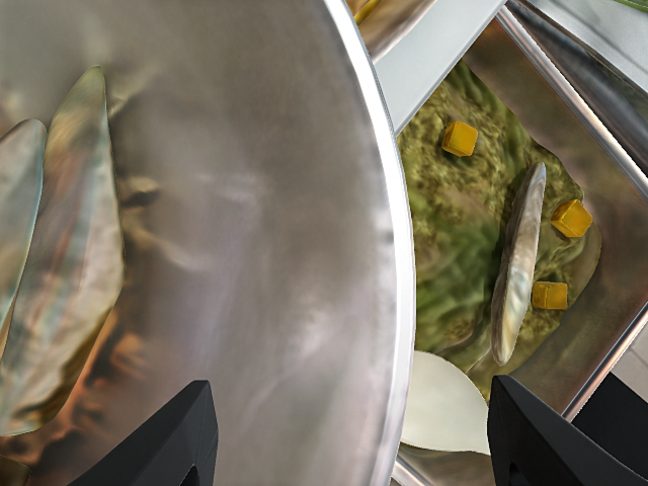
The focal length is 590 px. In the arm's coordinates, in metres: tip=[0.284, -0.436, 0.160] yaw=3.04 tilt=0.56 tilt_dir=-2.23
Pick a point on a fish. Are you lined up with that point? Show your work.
Fish: at (515, 269)
Where the gripper would land: (269, 331)
Error right in the image ≈ 0.172 m
Error up in the image ≈ 0.003 m
Image right, in the arm's axes = (cos(yaw), sin(yaw)) = (cos(3.04), sin(3.04)) = (-0.995, 0.101)
Image up, in the arm's axes = (-sin(yaw), cos(yaw)) = (-0.101, -0.995)
Move = error right * image right + error up * image up = 0.172 * (-0.995, 0.101) + 0.003 * (-0.101, -0.995) = (-0.171, 0.014) m
New position = tip + move = (0.284, -0.436) + (-0.171, 0.014) = (0.113, -0.422) m
Length of the move = sqrt((-0.171)^2 + 0.014^2) = 0.172 m
Lined up (within 0.02 m)? 0.172 >= 0.02, so no
